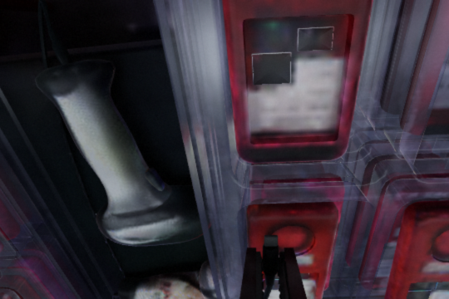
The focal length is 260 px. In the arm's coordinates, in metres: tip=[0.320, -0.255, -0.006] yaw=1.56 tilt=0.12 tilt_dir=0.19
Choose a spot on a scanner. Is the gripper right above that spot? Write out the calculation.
Scanner: at (75, 89)
Where the gripper would land: (267, 227)
Gap right in the picture ~ -0.118 m
Gap up in the picture ~ 0.058 m
Picture right, in the arm's axes = (cos(yaw), sin(yaw)) = (cos(1.56), sin(1.56)) = (0.011, 1.000)
Picture up, in the arm's axes = (-sin(yaw), cos(yaw)) = (-1.000, 0.011)
Move = gap right * picture right + gap up * picture up = -0.118 * (0.011, 1.000) + 0.058 * (-1.000, 0.011) = (-0.059, -0.117) m
Target = tip + move = (0.320, -0.255) + (-0.059, -0.117) = (0.261, -0.372) m
Length of the move = sqrt((-0.059)**2 + (-0.117)**2) = 0.131 m
Lined up (within 0.02 m)? 0.131 >= 0.02, so no
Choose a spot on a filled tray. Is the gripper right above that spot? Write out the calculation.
Filled tray: at (34, 204)
Where the gripper would land: (267, 227)
Gap right in the picture ~ -0.189 m
Gap up in the picture ~ -0.040 m, after correcting for the viewing angle (in raw pixels, the point is above the landing spot)
Picture right, in the arm's axes = (cos(yaw), sin(yaw)) = (cos(1.56), sin(1.56)) = (0.011, 1.000)
Picture up, in the arm's axes = (-sin(yaw), cos(yaw)) = (-1.000, 0.011)
Move = gap right * picture right + gap up * picture up = -0.189 * (0.011, 1.000) + (-0.040) * (-1.000, 0.011) = (0.038, -0.189) m
Target = tip + move = (0.320, -0.255) + (0.038, -0.189) = (0.358, -0.444) m
Length of the move = sqrt(0.038**2 + (-0.189)**2) = 0.193 m
Lined up (within 0.02 m)? 0.193 >= 0.02, so no
